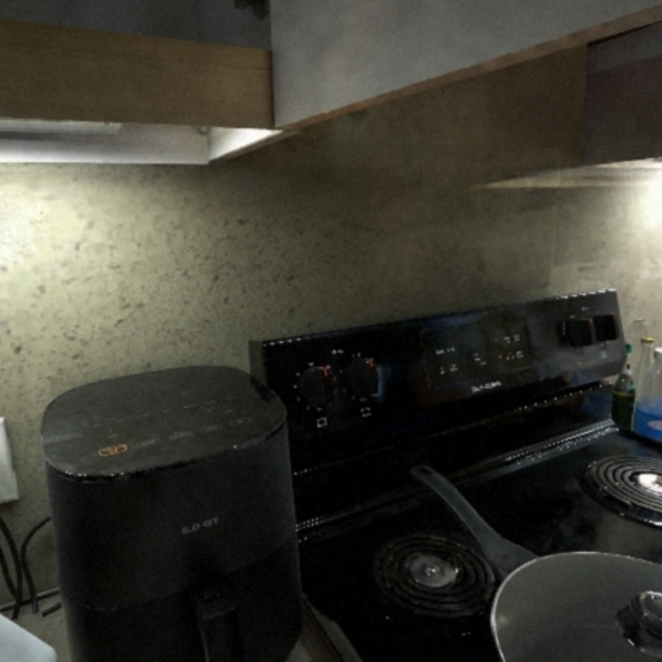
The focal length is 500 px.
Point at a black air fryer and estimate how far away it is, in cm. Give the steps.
Location: (129, 467)
Edge pixels: (52, 530), (294, 508)
Size in the image = sqrt((294 - 52)^2 + (530 - 508)^2) = 243 px
True size ≈ 23.9 cm
Distance = focal length * true size / size in the image = 500 * 23.9 / 243 = 49.2 cm
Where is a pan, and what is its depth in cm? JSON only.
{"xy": [496, 554], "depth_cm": 56.2}
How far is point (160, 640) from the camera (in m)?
0.48
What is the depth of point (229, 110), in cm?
43.7
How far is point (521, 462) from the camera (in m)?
0.89
